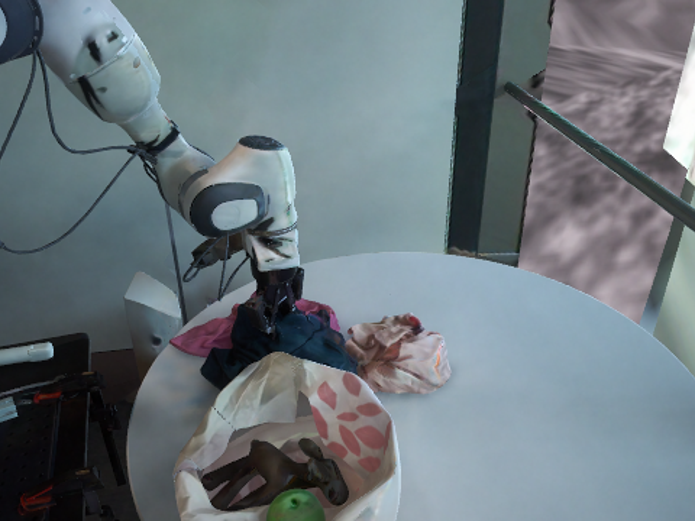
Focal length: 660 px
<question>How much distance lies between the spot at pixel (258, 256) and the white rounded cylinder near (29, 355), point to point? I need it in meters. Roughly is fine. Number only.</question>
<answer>0.5</answer>
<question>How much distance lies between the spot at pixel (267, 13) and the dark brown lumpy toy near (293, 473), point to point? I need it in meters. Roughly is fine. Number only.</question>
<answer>1.5</answer>
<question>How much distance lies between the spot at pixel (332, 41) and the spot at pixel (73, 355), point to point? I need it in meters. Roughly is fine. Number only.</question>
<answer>1.3</answer>
